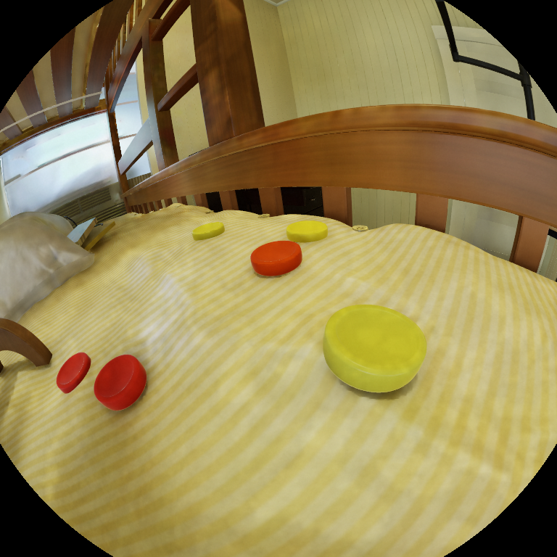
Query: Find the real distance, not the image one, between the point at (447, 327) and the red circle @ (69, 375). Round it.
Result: 20 centimetres
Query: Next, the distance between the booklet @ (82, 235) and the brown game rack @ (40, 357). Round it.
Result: 31 centimetres
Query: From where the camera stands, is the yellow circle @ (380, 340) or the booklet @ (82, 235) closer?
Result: the yellow circle
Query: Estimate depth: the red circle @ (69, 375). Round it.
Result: 8 centimetres
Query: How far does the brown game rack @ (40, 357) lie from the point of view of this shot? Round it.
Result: 10 centimetres
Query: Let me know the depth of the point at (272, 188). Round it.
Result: 27 centimetres
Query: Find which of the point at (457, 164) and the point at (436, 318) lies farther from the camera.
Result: the point at (457, 164)
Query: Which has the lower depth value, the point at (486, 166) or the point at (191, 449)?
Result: the point at (191, 449)
